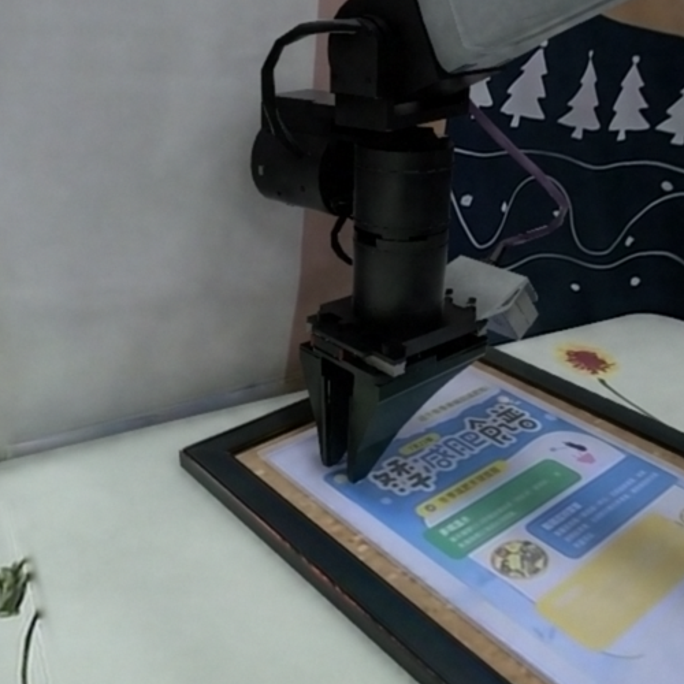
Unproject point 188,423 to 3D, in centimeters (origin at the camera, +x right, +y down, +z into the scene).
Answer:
(-11.7, 6.2, 59.0)

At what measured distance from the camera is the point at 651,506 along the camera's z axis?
1.612 feet

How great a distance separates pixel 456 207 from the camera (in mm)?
623

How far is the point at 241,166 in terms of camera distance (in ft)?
1.743

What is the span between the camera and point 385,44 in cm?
37.9

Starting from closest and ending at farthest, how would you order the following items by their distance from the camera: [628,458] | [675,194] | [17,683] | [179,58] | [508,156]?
[17,683], [179,58], [628,458], [508,156], [675,194]

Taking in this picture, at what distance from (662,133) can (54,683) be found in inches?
25.48

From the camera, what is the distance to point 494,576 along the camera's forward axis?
17.02 inches

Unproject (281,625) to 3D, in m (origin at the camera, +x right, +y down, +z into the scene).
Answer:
(-0.032, 0.151, 0.413)

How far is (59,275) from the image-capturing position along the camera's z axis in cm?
49.2

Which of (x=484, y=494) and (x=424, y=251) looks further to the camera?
(x=484, y=494)

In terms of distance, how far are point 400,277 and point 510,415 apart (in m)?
0.195

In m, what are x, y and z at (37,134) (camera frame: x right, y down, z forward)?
(-0.184, -0.125, 0.464)

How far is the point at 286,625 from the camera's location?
413 mm

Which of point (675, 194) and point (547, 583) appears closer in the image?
point (547, 583)

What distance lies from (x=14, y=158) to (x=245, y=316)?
0.194 m

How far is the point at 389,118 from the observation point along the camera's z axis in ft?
1.294

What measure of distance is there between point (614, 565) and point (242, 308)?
303 mm

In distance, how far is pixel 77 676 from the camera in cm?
38.2

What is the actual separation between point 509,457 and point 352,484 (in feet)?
0.376

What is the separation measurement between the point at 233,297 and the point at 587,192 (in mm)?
352

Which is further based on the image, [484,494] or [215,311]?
[215,311]

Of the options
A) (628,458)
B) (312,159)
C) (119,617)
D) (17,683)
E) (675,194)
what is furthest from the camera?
(675,194)
